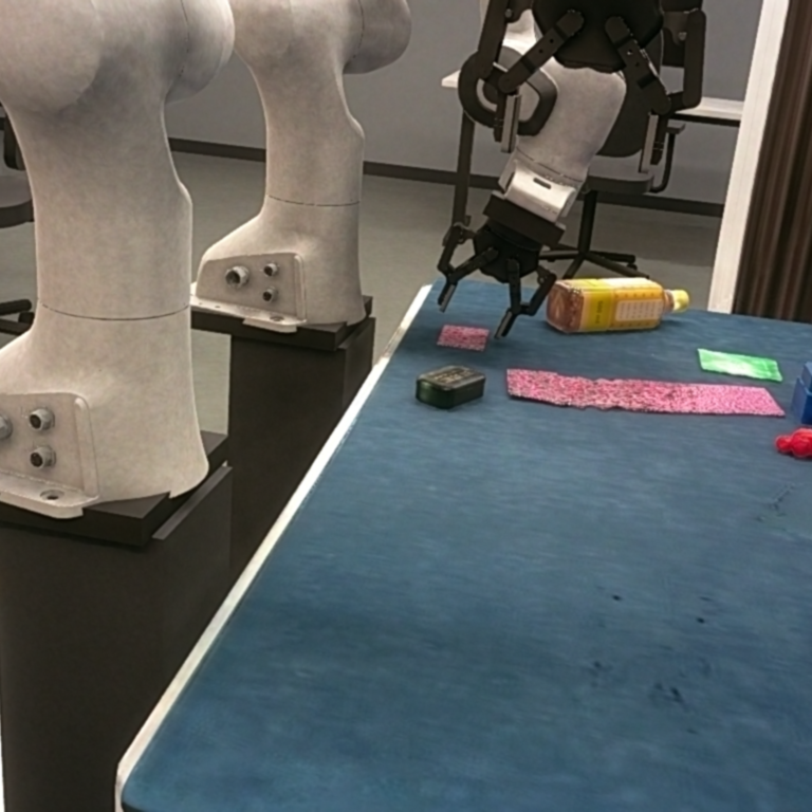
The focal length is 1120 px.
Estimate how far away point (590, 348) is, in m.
1.381
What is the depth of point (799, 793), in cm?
62.3
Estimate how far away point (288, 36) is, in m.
1.133
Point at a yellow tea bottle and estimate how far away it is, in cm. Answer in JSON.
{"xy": [572, 305], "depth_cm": 140.8}
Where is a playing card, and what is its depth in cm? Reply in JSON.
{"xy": [541, 380], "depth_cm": 123.1}
